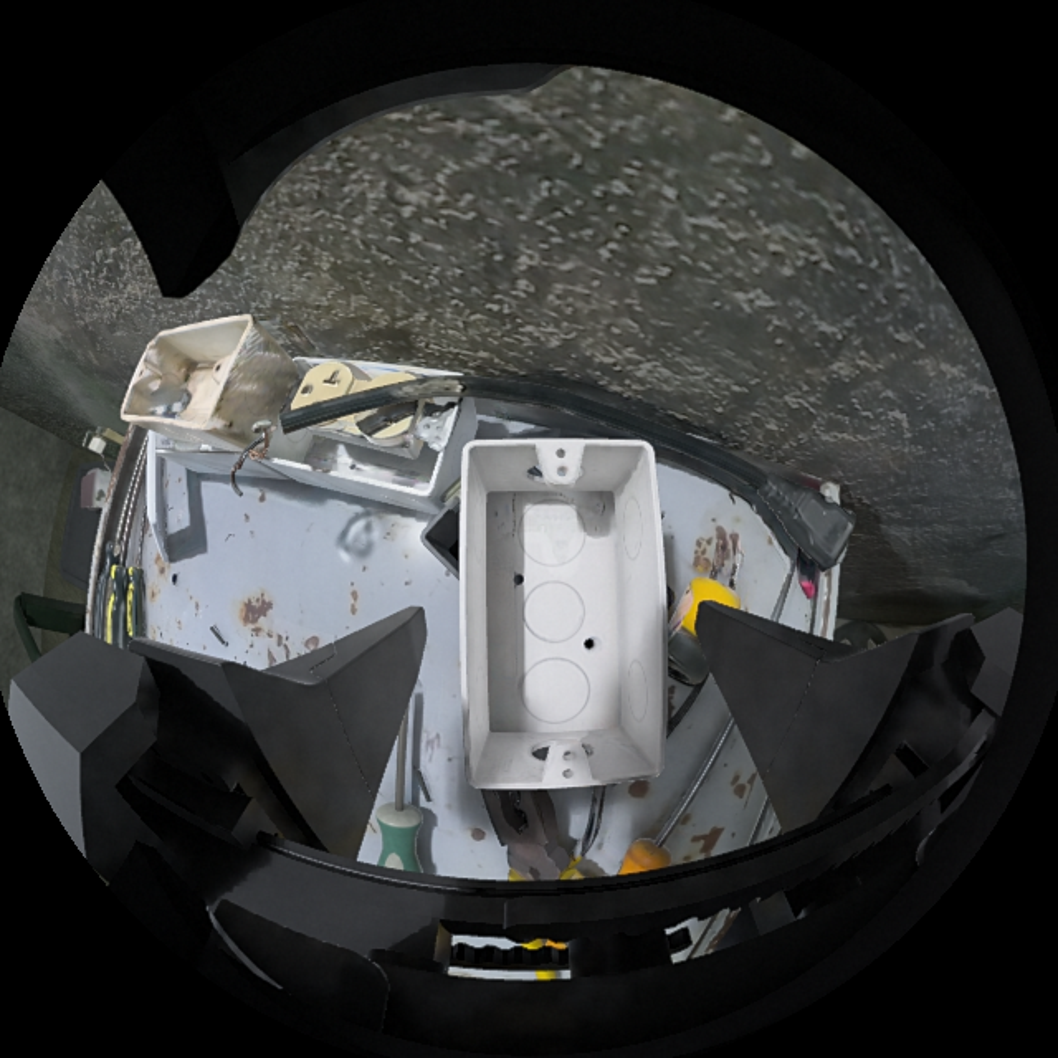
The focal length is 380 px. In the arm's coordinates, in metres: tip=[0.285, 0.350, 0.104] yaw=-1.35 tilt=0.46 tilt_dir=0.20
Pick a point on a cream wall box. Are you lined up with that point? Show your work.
Cream wall box: at (240, 367)
Spot straight below the gripper: (555, 618)
Error right in the image ≈ -0.136 m
Error up in the image ≈ 0.099 m
Image right, in the arm's axes = (cos(yaw), sin(yaw)) = (cos(-1.35), sin(-1.35)) = (0.219, -0.976)
Image up, in the arm's axes = (-sin(yaw), cos(yaw)) = (0.976, 0.219)
Move = error right · image right + error up · image up = -0.136 · (0.219, -0.976) + 0.099 · (0.976, 0.219) = (0.067, 0.154) m
New position = tip + move = (0.285, 0.350) + (0.067, 0.154) = (0.352, 0.504) m
Length of the move = √(0.067² + 0.154²) = 0.168 m
Lined up (within 0.02 m)? 0.168 ≥ 0.02, so no
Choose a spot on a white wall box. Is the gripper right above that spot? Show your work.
White wall box: at (536, 531)
Spot straight below the gripper: (555, 618)
Error right in the image ≈ -0.007 m
Error up in the image ≈ 0.034 m
Image right, in the arm's axes = (cos(yaw), sin(yaw)) = (cos(-1.35), sin(-1.35)) = (0.219, -0.976)
Image up, in the arm's axes = (-sin(yaw), cos(yaw)) = (0.976, 0.219)
Move = error right · image right + error up · image up = -0.007 · (0.219, -0.976) + 0.034 · (0.976, 0.219) = (0.032, 0.014) m
New position = tip + move = (0.285, 0.350) + (0.032, 0.014) = (0.317, 0.364) m
Length of the move = √(0.032² + 0.014²) = 0.035 m
Lined up (within 0.02 m)? 0.035 ≥ 0.02, so no
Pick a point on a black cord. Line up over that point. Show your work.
Black cord: at (815, 533)
Spot straight below the gripper: (555, 618)
Error right in the image ≈ 0.132 m
Error up in the image ≈ 0.033 m
Image right, in the arm's axes = (cos(yaw), sin(yaw)) = (cos(-1.35), sin(-1.35)) = (0.219, -0.976)
Image up, in the arm's axes = (-sin(yaw), cos(yaw)) = (0.976, 0.219)
Move = error right · image right + error up · image up = 0.132 · (0.219, -0.976) + 0.033 · (0.976, 0.219) = (0.061, -0.122) m
New position = tip + move = (0.285, 0.350) + (0.061, -0.122) = (0.346, 0.228) m
Length of the move = √(0.061² + (-0.122)²) = 0.136 m
Lined up already (within 0.02 m)? 0.136 ≥ 0.02, so no
